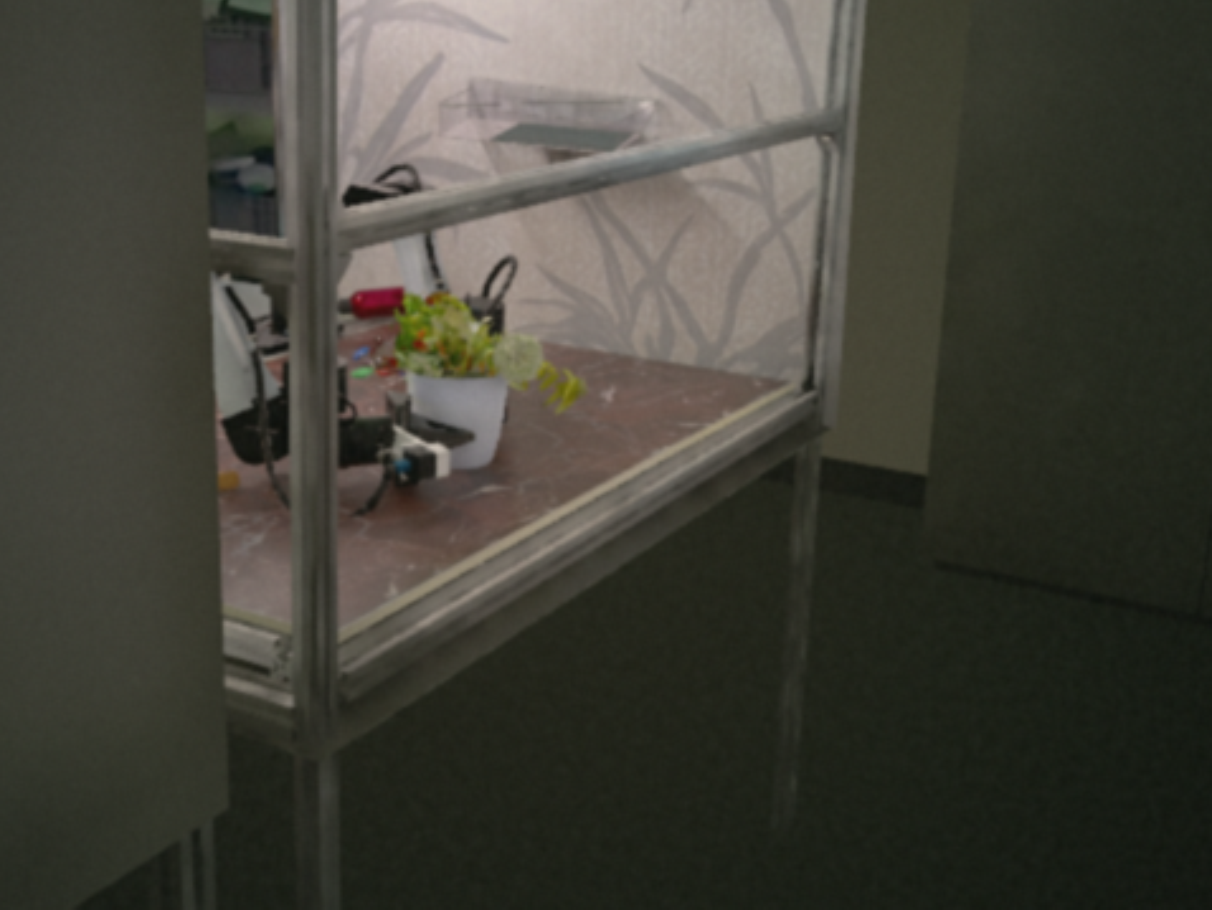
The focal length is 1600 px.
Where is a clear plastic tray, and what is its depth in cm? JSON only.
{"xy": [619, 117], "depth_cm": 249.5}
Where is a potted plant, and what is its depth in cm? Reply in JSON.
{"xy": [480, 368], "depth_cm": 196.9}
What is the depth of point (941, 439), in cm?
356.9
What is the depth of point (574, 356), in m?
2.488
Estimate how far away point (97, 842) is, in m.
1.171
